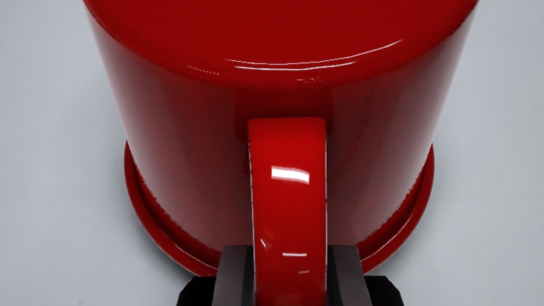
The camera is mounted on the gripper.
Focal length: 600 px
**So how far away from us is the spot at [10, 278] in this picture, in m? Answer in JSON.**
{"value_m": 0.177}

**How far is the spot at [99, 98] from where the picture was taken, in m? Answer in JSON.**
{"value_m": 0.203}

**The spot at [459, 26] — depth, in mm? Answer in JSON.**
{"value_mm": 101}

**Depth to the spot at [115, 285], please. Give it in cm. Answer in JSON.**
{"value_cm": 17.7}

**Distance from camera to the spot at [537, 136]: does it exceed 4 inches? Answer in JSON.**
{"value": true}

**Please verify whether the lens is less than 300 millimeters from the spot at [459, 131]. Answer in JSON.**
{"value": true}

